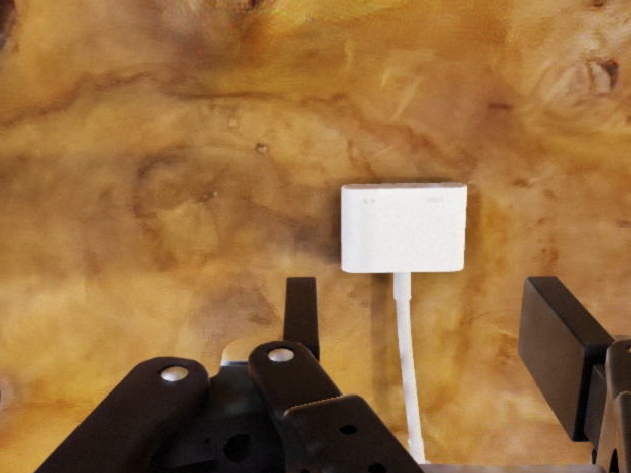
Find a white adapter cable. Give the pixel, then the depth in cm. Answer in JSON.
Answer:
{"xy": [432, 224], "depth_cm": 20.7}

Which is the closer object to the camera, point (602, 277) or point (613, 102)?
point (613, 102)

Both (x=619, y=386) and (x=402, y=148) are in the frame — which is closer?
(x=619, y=386)

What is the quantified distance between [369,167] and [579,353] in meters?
0.10

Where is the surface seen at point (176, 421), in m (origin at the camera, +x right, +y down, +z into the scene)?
(-0.022, 0.029, 0.106)

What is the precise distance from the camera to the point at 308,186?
0.21 meters

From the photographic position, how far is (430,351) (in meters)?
0.23

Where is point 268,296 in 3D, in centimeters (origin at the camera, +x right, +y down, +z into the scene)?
(-1.5, 1.9, 22.0)

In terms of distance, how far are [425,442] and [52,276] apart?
0.450 ft

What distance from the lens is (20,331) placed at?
185 mm

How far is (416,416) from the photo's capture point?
0.23 meters

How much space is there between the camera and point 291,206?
0.21 m

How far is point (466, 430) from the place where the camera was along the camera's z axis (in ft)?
0.79

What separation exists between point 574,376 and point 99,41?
0.14 m

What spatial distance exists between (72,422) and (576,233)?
0.16m

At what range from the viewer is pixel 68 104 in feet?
0.59

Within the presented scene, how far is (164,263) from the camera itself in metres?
0.21

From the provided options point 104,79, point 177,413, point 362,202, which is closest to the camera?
point 177,413
